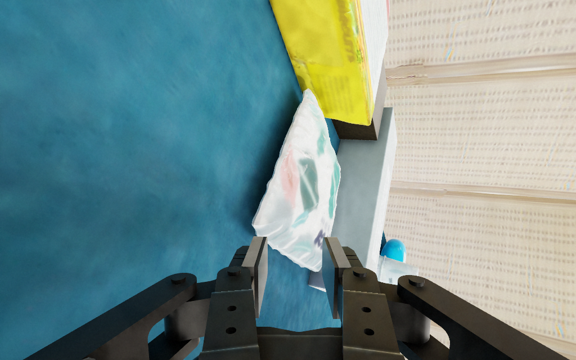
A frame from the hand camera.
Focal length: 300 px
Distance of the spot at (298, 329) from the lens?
34.0 cm
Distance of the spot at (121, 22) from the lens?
12.4 cm
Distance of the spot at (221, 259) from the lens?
20.0 cm
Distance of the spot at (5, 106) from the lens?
9.4 cm
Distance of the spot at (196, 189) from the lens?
17.3 cm
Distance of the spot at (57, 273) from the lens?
11.2 cm
